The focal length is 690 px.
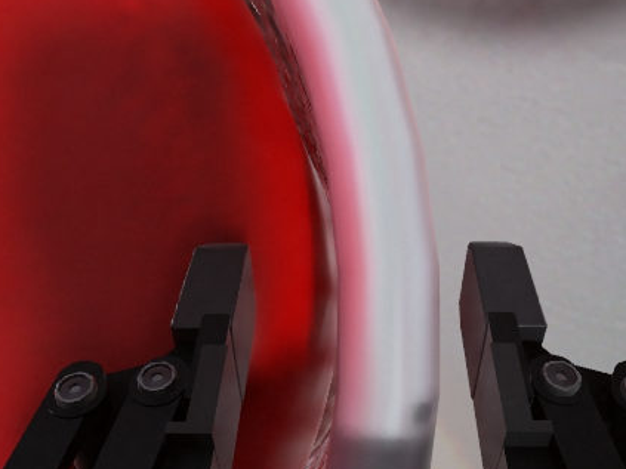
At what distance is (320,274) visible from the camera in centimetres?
13.2

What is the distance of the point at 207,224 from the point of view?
0.127 m

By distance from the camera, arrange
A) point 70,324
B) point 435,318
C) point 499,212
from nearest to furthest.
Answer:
point 435,318
point 70,324
point 499,212

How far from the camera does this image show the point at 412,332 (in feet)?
0.317

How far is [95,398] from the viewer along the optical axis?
0.087 metres

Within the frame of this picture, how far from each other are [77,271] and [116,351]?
1.8 centimetres

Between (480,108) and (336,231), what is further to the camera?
(480,108)

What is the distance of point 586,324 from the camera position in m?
0.335

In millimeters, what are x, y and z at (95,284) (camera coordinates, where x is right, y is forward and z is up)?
(-40, 130, -9)

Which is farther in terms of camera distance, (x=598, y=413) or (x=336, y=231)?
(x=336, y=231)

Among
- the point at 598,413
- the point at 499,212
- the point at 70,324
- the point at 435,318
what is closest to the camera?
the point at 598,413

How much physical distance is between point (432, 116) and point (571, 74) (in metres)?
0.075

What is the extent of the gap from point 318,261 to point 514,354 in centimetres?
5.1

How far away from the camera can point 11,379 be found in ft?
0.416

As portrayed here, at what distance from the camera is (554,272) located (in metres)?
0.342

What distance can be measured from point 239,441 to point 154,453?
45 mm

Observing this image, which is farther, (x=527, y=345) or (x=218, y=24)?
(x=218, y=24)

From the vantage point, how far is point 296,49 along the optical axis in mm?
109

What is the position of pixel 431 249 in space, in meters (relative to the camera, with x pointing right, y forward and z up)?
(0.018, 0.102, -0.002)

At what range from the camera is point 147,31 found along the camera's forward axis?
0.133m

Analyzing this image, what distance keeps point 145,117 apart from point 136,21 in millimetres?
19

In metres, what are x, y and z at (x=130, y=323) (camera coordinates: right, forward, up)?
(-0.033, 0.127, -0.016)

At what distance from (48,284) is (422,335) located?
7.4cm
